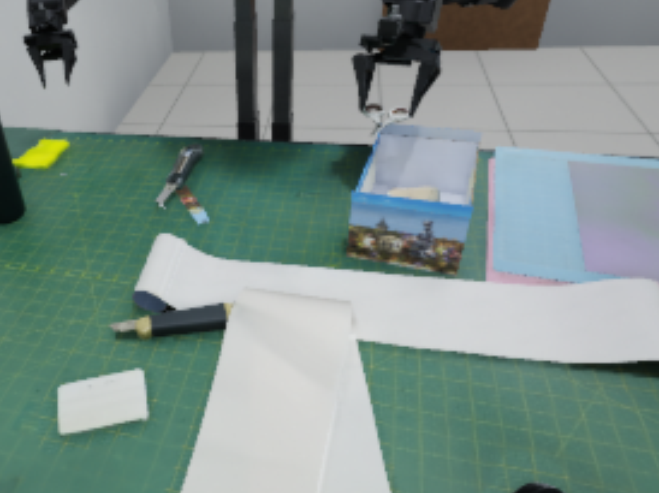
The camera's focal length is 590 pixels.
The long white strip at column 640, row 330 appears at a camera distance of 30 inches.
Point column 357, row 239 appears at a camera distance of 34 inches.
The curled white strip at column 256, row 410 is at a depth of 25 inches.
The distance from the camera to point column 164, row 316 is 28 inches.
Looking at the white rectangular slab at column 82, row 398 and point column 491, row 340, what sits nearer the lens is the white rectangular slab at column 82, row 398.
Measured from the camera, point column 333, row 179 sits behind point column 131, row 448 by 18 inches.
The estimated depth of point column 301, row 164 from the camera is 43 inches.
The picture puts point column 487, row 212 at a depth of 39 inches.
